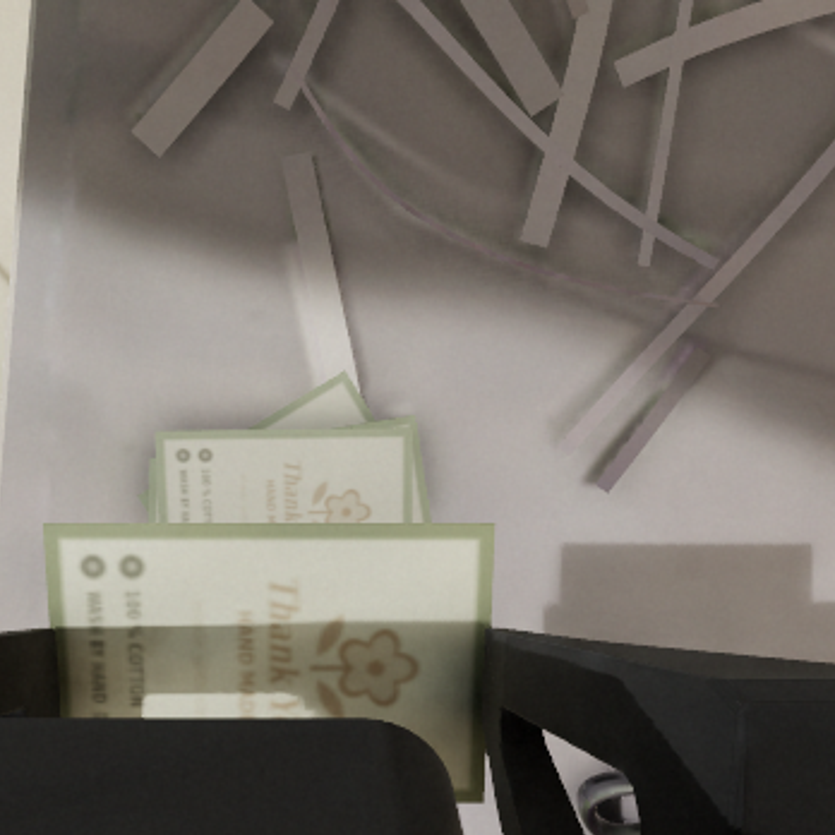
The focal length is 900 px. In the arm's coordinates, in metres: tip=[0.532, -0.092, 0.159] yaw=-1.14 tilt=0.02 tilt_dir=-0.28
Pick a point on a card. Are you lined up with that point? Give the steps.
Card: pixel (423, 505)
Spot straight below the gripper: (291, 502)
Error right in the image ≈ 0.034 m
Error up in the image ≈ -0.002 m
Image right, in the arm's axes = (cos(yaw), sin(yaw)) = (cos(-1.14), sin(-1.14)) = (0.418, -0.909)
Image up, in the arm's axes = (-sin(yaw), cos(yaw)) = (0.909, 0.418)
Move = error right · image right + error up · image up = 0.034 · (0.418, -0.909) + (-0.002) · (0.909, 0.418) = (0.012, -0.032) m
Goal = tip + move = (0.532, -0.092) + (0.012, -0.032) = (0.544, -0.124) m
Length of the move = √(0.012² + (-0.032)²) = 0.034 m
Lined up (within 0.02 m)? 0.034 ≥ 0.02, so no
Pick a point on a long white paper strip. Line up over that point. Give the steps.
Long white paper strip: pixel (332, 322)
Spot straight below the gripper: (291, 502)
Error right in the image ≈ 0.011 m
Error up in the image ≈ 0.045 m
Image right, in the arm's axes = (cos(yaw), sin(yaw)) = (cos(-1.14), sin(-1.14)) = (0.418, -0.909)
Image up, in the arm's axes = (-sin(yaw), cos(yaw)) = (0.909, 0.418)
Move = error right · image right + error up · image up = 0.011 · (0.418, -0.909) + 0.045 · (0.909, 0.418) = (0.046, 0.009) m
Goal = tip + move = (0.532, -0.092) + (0.046, 0.009) = (0.578, -0.083) m
Length of the move = √(0.046² + 0.009²) = 0.047 m
Lined up to begin with (within 0.02 m)? 0.047 ≥ 0.02, so no
